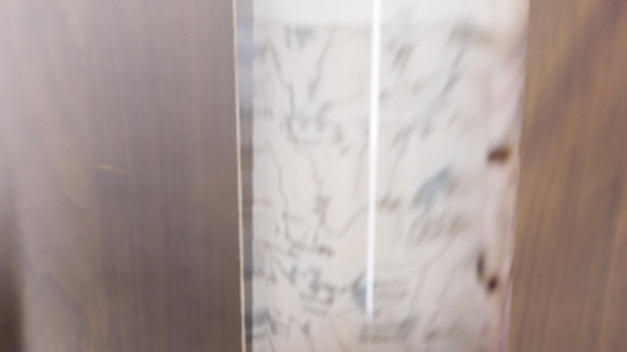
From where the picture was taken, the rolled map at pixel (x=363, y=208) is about 15 cm away.
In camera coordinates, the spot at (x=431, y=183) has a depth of 15 cm.
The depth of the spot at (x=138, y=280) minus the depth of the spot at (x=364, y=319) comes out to 16 cm.
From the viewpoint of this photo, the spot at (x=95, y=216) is 30 cm away.
